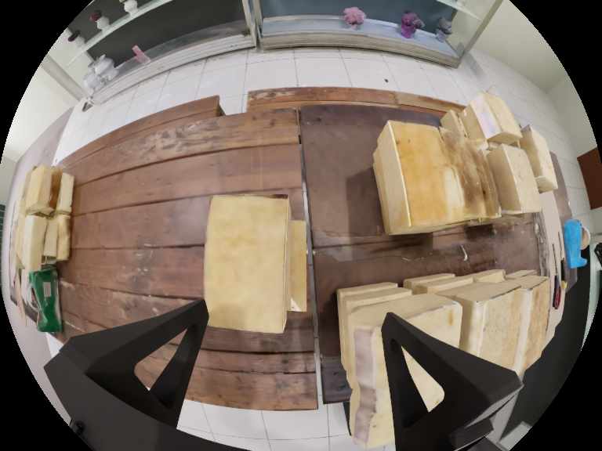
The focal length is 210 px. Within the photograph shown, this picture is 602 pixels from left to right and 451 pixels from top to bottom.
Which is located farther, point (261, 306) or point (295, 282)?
point (295, 282)

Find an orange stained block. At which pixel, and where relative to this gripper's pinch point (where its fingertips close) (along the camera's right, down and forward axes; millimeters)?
(434, 189), offset (160, -92, 107)

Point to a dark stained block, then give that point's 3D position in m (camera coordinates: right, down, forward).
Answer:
[457, 146], at (0.217, -0.110, 0.223)

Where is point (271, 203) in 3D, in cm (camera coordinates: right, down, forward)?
(-2.9, -2.1, 20.7)

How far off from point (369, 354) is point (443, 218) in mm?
168

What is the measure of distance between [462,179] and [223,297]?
1.034ft

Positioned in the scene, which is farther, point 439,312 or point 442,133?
point 442,133

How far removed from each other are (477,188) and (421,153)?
3.90 inches

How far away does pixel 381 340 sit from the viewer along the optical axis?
0.451 ft

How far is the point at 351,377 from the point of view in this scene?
0.741 ft

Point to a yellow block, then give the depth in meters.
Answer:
(249,236), 0.201 meters

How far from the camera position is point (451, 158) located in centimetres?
21.9

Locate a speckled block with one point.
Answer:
[514,180]

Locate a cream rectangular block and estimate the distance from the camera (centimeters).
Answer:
[465, 279], 23.9 centimeters

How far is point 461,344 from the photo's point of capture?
15.3cm

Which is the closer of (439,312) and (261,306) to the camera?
(439,312)

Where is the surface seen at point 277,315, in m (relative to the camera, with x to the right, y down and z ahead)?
(-0.023, 0.086, 0.188)

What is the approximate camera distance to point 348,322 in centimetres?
17.2

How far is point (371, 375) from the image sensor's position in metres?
0.133

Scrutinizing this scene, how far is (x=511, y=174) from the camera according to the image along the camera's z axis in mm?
224

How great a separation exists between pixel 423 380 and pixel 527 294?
18.1cm

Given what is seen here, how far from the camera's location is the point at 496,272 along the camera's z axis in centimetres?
24.0
